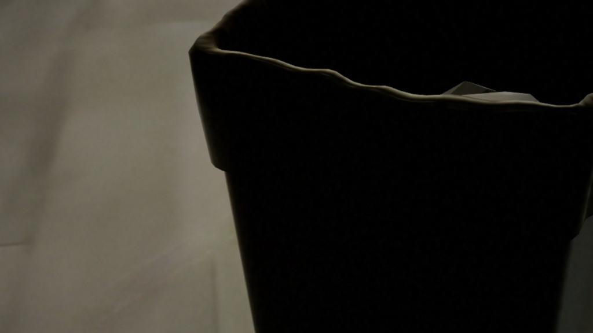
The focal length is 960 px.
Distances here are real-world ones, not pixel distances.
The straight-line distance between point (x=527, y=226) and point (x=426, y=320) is nine centimetres.
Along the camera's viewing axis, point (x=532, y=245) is forty-six centimetres out.
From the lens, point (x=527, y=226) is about forty-five centimetres away.
